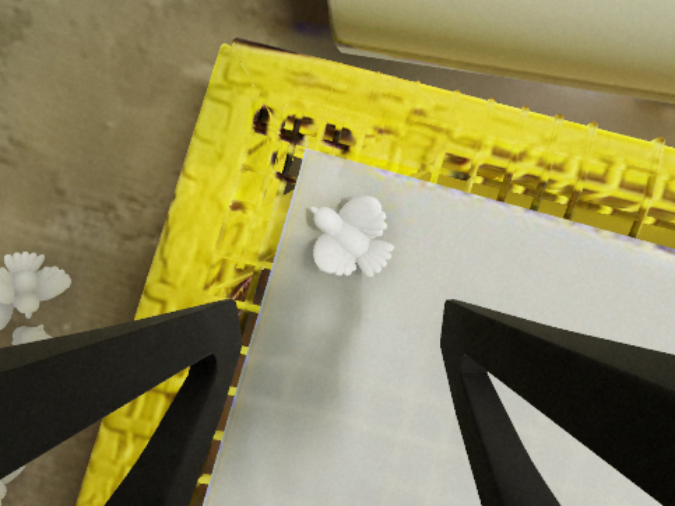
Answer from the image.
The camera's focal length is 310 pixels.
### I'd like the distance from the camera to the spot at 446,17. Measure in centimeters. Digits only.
11

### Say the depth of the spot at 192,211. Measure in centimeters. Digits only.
12

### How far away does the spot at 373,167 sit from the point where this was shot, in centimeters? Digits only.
12

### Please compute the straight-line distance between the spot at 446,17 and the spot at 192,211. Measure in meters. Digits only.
0.12

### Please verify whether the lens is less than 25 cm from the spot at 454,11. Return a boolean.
True

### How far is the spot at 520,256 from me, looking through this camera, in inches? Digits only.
4

